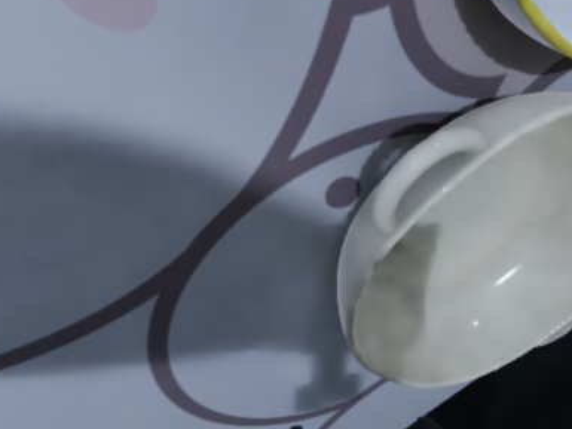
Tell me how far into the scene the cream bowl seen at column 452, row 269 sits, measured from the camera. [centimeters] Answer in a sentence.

In this image, the depth of the cream bowl seen at column 452, row 269 is roughly 23.5 centimeters.

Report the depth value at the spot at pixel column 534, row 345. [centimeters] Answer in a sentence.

The z-distance from the camera to the spot at pixel column 534, row 345 is 22.5 centimeters.

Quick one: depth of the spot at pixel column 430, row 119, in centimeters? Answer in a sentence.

The z-distance from the camera to the spot at pixel column 430, row 119 is 16.6 centimeters.

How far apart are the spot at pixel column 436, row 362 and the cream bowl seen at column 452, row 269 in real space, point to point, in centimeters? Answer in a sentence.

Measured point to point, the spot at pixel column 436, row 362 and the cream bowl seen at column 452, row 269 are 5.8 centimeters apart.

